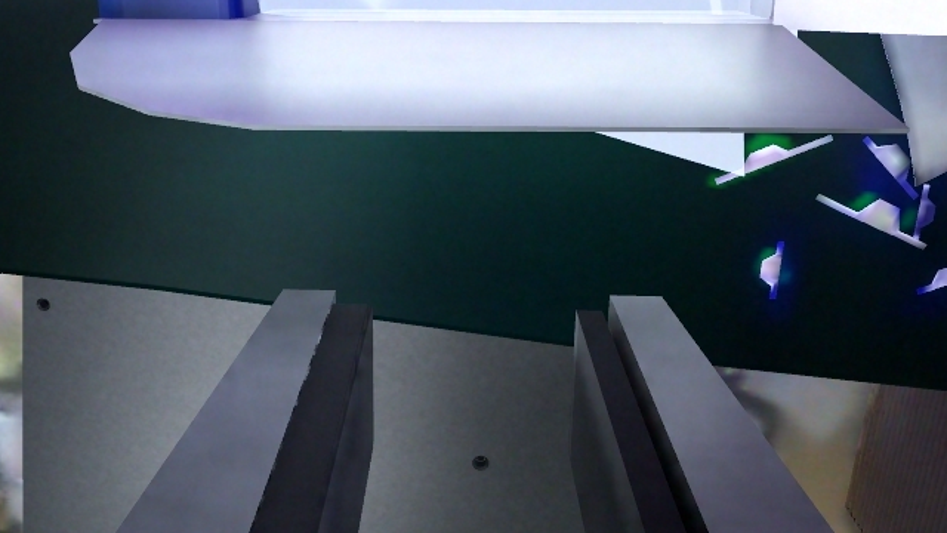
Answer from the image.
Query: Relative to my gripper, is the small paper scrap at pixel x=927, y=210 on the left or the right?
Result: Right
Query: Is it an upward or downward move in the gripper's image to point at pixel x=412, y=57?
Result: Up
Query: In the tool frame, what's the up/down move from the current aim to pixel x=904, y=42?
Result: 0.1 cm up
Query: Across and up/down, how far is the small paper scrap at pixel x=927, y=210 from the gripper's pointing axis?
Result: 16.0 cm right, 5.6 cm down
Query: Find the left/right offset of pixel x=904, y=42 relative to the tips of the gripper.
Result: 14.5 cm right
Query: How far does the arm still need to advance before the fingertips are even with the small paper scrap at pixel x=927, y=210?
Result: Approximately 26.3 cm
